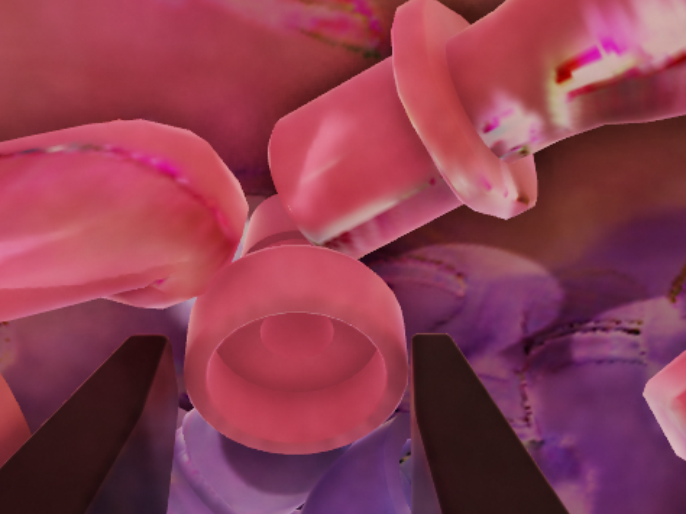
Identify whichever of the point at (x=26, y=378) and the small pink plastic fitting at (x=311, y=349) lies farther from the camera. The point at (x=26, y=378)
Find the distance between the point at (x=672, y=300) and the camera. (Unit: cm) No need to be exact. 15 cm
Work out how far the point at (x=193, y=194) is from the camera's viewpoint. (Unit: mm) 117 mm
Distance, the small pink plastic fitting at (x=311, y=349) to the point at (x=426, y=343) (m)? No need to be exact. 0.02 m
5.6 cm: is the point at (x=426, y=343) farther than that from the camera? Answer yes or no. Yes
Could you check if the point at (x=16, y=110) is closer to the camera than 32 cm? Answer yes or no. Yes
